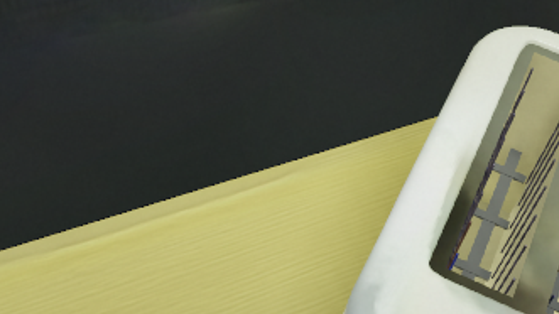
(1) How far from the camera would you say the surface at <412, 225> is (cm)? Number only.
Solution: 31.2
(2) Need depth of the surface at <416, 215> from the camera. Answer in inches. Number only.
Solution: 12.4
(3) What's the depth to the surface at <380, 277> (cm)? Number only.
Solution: 29.6
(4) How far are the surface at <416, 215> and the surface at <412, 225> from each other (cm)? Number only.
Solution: 0.5
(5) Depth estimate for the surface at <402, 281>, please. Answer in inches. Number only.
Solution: 11.6
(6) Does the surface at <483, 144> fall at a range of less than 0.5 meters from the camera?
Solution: yes
